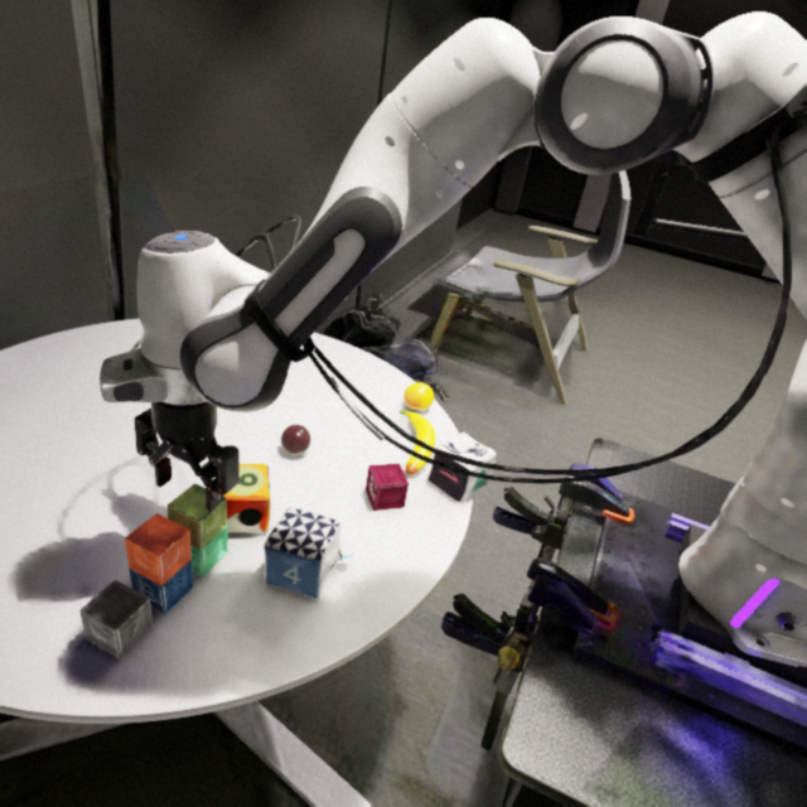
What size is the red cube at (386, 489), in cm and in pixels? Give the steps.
Actual size ≈ 7.4 cm
Endpoints: (385, 464), (388, 509)
Apparent size = sqrt((388 - 385)^2 + (509 - 464)^2) = 45 px
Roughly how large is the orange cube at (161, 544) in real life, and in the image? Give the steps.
Actual size ≈ 8.1 cm
Endpoints: (133, 570), (182, 526)
Apparent size = sqrt((182 - 133)^2 + (570 - 526)^2) = 66 px
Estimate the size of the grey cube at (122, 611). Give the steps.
Actual size ≈ 8.1 cm
Endpoints: (92, 642), (141, 593)
Apparent size = sqrt((141 - 92)^2 + (642 - 593)^2) = 69 px
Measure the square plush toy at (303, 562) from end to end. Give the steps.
Actual size ≈ 10.8 cm
Endpoints: (295, 592), (318, 514)
Apparent size = sqrt((318 - 295)^2 + (592 - 514)^2) = 81 px
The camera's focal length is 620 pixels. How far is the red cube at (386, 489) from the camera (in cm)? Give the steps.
Distance from the camera = focal length * actual size / apparent size = 620 * 7.4 / 45 = 102.0 cm
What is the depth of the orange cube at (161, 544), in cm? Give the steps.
Distance from the camera = focal length * actual size / apparent size = 620 * 8.1 / 66 = 76.1 cm
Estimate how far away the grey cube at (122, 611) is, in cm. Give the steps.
Distance from the camera = focal length * actual size / apparent size = 620 * 8.1 / 69 = 72.8 cm
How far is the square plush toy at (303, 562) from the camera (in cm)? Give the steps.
Distance from the camera = focal length * actual size / apparent size = 620 * 10.8 / 81 = 82.7 cm
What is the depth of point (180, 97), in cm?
156.7
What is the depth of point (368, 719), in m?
1.475
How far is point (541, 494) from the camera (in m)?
2.297
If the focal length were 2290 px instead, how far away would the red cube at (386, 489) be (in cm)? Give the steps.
Distance from the camera = focal length * actual size / apparent size = 2290 * 7.4 / 45 = 376.6 cm
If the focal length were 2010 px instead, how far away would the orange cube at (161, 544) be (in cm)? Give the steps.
Distance from the camera = focal length * actual size / apparent size = 2010 * 8.1 / 66 = 246.7 cm
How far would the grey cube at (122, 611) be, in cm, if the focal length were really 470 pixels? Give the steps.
Distance from the camera = focal length * actual size / apparent size = 470 * 8.1 / 69 = 55.2 cm
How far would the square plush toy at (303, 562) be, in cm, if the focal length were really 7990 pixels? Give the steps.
Distance from the camera = focal length * actual size / apparent size = 7990 * 10.8 / 81 = 1065.3 cm
